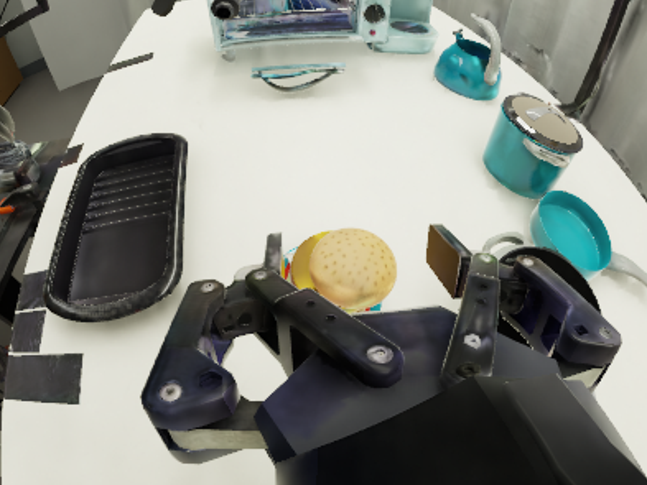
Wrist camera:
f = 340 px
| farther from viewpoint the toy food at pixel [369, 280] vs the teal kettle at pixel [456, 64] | The teal kettle. |
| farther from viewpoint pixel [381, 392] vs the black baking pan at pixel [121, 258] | The black baking pan at pixel [121, 258]. |
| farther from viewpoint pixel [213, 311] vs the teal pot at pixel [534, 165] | The teal pot at pixel [534, 165]. |
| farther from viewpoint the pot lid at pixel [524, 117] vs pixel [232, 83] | Pixel [232, 83]. |
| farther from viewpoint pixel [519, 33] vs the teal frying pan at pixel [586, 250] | Pixel [519, 33]. |
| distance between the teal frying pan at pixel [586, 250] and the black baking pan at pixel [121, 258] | 20.9 inches. |
